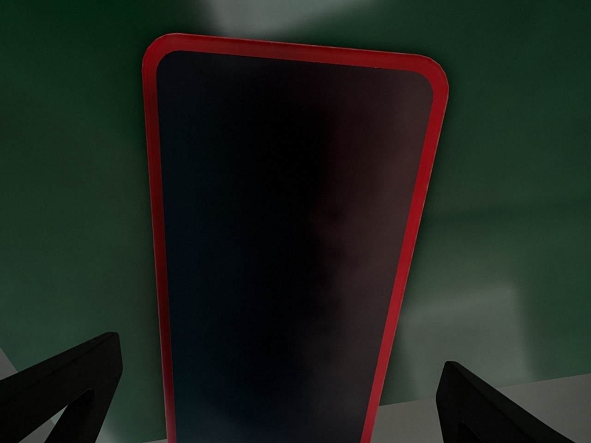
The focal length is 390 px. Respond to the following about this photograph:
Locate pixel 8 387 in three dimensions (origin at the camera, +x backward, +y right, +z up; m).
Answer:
(-0.072, -0.052, -0.030)

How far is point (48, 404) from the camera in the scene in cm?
7.9

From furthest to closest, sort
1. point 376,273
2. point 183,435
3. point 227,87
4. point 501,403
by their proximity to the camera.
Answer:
point 183,435 > point 376,273 > point 227,87 > point 501,403

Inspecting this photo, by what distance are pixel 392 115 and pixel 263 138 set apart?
0.04 metres

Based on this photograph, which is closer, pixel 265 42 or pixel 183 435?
pixel 265 42

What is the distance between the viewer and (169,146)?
112mm

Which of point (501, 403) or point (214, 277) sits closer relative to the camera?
point (501, 403)

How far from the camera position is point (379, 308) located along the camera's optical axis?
5.17 inches

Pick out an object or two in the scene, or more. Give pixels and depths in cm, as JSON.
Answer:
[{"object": "red phone", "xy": [278, 290], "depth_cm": 13.0}]

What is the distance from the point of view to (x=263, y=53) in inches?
4.02

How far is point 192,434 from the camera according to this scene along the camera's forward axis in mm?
158

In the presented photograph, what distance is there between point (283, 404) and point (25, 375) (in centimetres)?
9.6

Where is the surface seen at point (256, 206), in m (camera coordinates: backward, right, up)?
(-0.118, -0.012, 0.005)

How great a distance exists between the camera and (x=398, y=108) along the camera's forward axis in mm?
106

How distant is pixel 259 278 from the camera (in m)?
0.13

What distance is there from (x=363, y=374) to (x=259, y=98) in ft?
0.33

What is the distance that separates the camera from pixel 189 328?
13.7 centimetres

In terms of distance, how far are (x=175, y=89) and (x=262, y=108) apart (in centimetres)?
2.4
